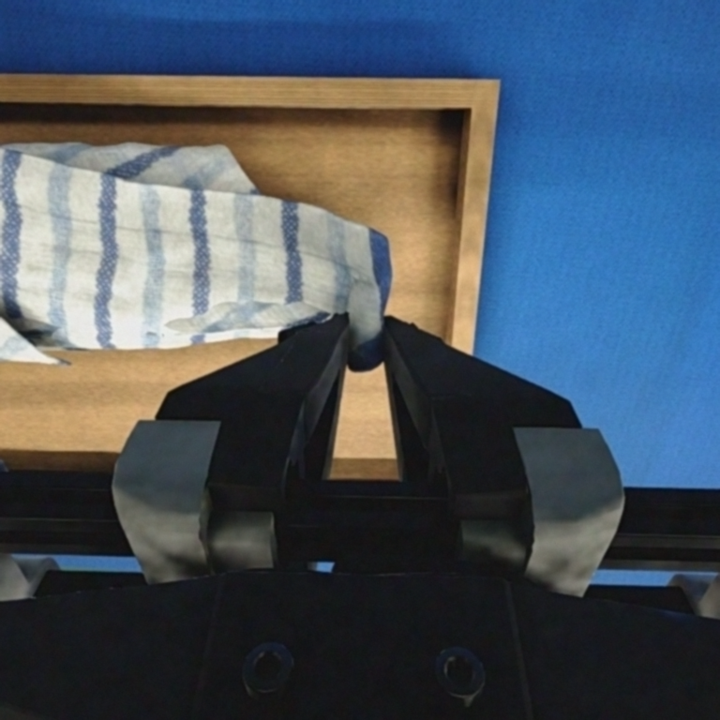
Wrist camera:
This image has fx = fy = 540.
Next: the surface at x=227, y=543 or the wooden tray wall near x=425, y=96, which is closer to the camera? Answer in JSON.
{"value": "surface at x=227, y=543"}
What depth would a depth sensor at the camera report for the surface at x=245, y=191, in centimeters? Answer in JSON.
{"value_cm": 17.8}
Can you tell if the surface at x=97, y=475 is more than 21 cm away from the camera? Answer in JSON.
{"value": false}
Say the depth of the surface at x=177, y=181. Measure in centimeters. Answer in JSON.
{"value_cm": 16.8}
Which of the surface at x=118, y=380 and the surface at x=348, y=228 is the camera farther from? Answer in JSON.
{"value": "surface at x=118, y=380"}
